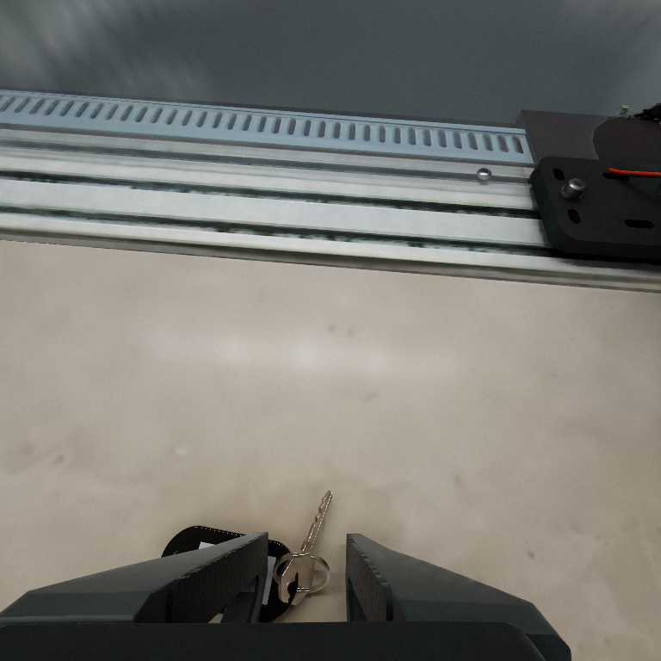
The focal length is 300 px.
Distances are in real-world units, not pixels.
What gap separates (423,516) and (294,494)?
52 mm

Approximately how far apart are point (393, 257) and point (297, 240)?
2.24 inches

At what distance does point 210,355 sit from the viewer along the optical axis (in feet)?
0.479

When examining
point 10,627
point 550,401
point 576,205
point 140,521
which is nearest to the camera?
point 10,627

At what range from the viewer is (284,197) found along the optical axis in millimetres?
200

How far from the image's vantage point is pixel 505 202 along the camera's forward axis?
0.195 metres

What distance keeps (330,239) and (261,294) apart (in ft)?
0.188

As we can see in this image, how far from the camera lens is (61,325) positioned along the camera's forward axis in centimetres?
15.1

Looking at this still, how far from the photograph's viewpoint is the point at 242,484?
4.83 inches

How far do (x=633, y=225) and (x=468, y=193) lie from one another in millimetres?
92

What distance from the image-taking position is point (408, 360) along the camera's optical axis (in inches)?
5.81

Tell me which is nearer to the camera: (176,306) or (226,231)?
(176,306)

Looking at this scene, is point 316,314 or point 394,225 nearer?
point 316,314

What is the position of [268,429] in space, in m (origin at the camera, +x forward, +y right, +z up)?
(0.132, -0.027, -0.043)

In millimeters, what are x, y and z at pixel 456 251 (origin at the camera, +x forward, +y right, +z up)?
(177, 74, 46)

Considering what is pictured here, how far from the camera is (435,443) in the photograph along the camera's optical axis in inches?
5.17

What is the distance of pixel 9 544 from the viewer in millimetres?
112
